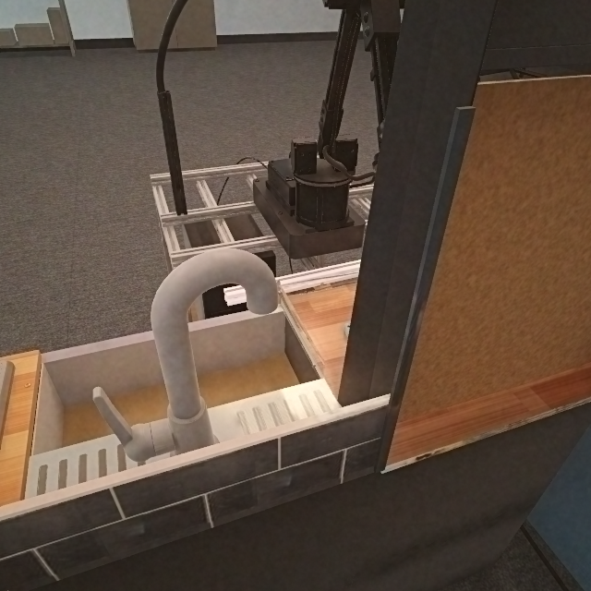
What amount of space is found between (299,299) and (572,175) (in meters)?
0.38

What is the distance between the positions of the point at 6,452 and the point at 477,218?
487mm

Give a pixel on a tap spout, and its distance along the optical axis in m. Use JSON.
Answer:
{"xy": [169, 316], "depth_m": 0.320}

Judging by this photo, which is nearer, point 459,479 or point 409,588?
point 459,479

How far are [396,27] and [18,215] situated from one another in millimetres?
1984

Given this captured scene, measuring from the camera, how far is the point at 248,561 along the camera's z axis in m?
0.47

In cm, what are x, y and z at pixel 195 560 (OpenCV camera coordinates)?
(-9.6, 25.4, 42.8)

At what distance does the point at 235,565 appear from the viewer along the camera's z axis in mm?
464

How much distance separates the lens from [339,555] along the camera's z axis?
0.55m

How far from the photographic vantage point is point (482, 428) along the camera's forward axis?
1.559 feet

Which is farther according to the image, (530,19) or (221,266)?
(221,266)

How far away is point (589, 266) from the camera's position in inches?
16.85

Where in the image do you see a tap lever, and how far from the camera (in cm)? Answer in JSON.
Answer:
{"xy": [137, 443], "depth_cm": 39.0}

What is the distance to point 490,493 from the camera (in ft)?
1.99

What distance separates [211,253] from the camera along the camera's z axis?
1.065 feet

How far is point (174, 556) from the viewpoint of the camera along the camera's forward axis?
1.346 feet

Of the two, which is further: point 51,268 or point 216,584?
point 51,268

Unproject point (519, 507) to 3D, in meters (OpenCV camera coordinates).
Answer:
(0.344, 0.326, 0.686)

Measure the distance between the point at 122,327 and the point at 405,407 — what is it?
3.635 feet
